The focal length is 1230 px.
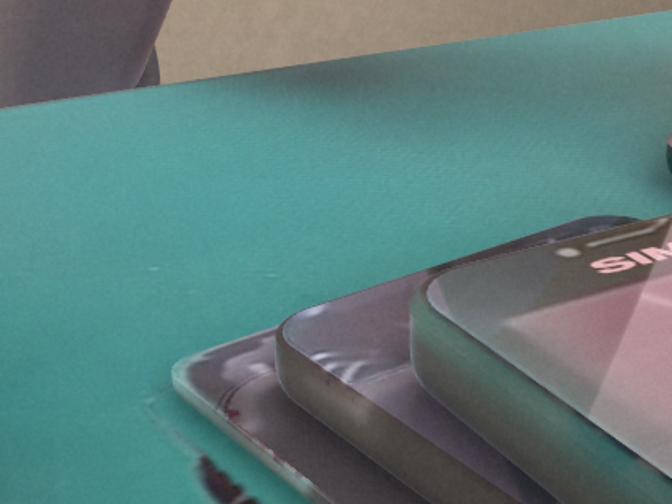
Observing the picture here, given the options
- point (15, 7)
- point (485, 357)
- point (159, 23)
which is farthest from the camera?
point (159, 23)

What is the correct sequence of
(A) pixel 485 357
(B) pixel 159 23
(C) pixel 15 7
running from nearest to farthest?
(A) pixel 485 357
(C) pixel 15 7
(B) pixel 159 23

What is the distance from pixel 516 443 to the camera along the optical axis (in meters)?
0.129

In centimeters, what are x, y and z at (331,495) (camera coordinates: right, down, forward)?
(0.0, 2.9, 14.7)

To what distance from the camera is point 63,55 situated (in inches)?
39.01

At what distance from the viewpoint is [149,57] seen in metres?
1.113

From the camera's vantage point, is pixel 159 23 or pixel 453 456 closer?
pixel 453 456

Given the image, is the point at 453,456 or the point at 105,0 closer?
the point at 453,456

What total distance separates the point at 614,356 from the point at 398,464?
3.0cm

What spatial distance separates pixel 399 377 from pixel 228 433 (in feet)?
0.085

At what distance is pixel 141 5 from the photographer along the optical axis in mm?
958

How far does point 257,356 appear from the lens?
178 millimetres

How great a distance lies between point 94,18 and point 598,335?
2.840 ft

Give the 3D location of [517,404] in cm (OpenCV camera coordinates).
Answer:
(1.9, 1.6, 12.7)

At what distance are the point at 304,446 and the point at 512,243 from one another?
5.5 cm

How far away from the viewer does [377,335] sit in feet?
0.539

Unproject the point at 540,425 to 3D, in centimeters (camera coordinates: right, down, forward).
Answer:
(2.1, 1.8, 12.4)

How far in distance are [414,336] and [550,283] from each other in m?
0.018

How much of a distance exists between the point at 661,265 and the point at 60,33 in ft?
2.820

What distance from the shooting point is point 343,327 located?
0.166m

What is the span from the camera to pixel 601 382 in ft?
0.415

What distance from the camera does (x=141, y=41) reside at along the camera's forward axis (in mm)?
1015
